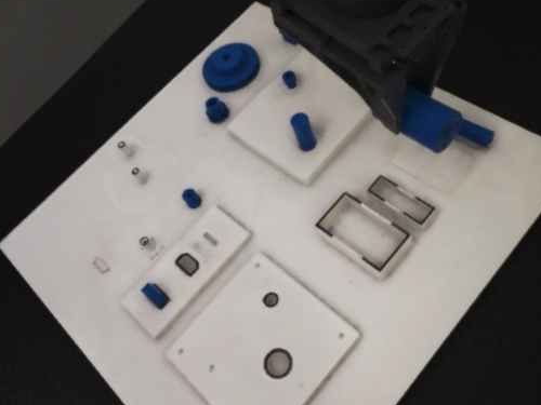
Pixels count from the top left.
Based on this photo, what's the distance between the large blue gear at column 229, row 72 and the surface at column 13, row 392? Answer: 14.0 inches
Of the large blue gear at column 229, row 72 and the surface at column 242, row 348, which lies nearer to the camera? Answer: the surface at column 242, row 348
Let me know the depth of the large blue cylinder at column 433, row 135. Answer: 14.0 inches
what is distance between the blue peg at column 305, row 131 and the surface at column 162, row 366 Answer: 8.9 inches
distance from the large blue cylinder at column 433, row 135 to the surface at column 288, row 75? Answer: 7.3 inches
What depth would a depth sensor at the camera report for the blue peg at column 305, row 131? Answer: 17.3 inches
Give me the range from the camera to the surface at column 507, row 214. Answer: 15.8 inches
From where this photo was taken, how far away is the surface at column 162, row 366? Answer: 16.5 inches
